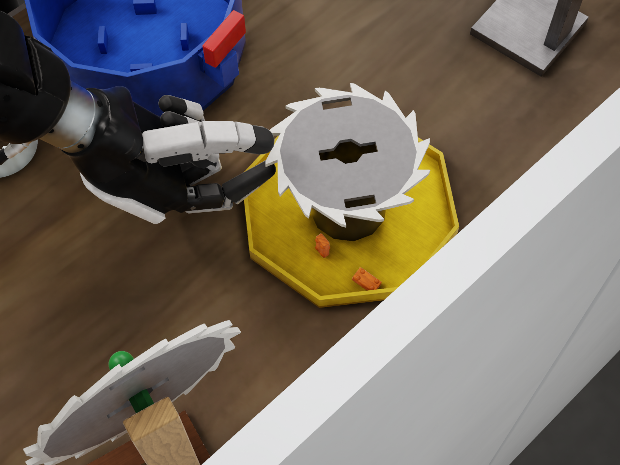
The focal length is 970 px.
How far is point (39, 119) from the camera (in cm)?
63.7
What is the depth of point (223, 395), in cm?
76.0
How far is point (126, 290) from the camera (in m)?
0.801
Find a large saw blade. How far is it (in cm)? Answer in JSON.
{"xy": [179, 361], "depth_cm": 62.0}
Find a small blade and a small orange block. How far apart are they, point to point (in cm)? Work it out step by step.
Small blade: at (402, 149), depth ≈ 76.3 cm
Small orange block: at (361, 280), depth ≈ 79.1 cm
Gap across the image ≈ 10.8 cm
Depth gap = 79.1 − 76.3 = 2.8 cm
Distance = √(gap across the image² + depth gap²) = √(10.8² + 2.8²) = 11.2 cm
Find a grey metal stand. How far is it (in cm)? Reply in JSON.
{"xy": [531, 21], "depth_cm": 91.5}
